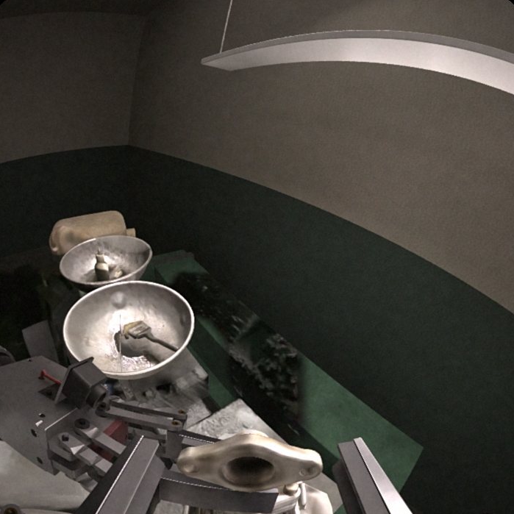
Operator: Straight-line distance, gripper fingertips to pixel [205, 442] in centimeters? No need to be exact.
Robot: Close to 6 centimetres.
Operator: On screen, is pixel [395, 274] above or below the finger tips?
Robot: Pixel [395, 274] appears above the finger tips in the photo.
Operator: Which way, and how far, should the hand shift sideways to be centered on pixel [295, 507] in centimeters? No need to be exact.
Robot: From here, 3 centimetres to the right.
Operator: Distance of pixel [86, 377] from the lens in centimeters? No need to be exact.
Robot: Somewhere near 12 centimetres.
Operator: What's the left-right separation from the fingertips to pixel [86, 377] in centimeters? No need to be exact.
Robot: 10 centimetres to the left or so.
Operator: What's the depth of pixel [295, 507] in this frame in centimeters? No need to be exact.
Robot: The depth is 12 centimetres.
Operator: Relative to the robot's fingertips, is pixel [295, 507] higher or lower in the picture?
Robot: Pixel [295, 507] is lower in the picture.
